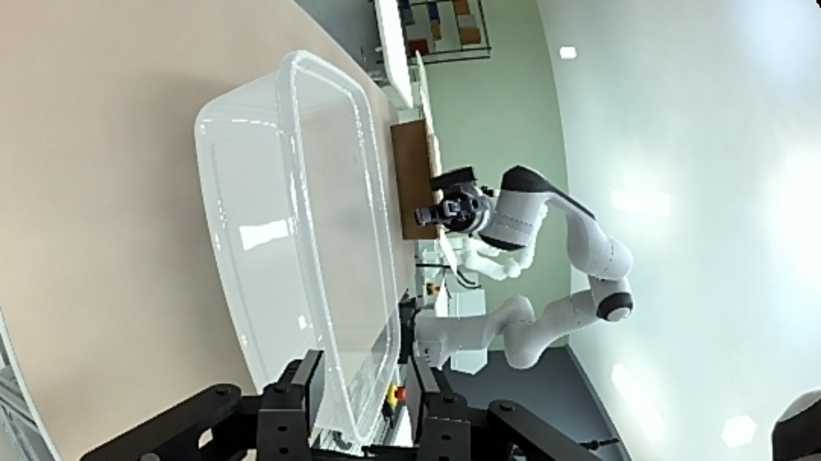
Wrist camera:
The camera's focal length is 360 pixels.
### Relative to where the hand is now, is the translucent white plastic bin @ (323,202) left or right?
left

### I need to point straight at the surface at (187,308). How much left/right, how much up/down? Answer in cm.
left: 13.3, then up: 0.7

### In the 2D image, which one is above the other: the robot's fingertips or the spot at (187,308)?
The spot at (187,308)

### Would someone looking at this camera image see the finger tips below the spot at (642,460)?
No

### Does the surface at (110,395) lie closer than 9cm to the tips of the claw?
No

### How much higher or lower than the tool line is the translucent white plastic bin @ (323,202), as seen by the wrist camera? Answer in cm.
up: 8.8

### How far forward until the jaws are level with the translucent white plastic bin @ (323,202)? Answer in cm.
28.3

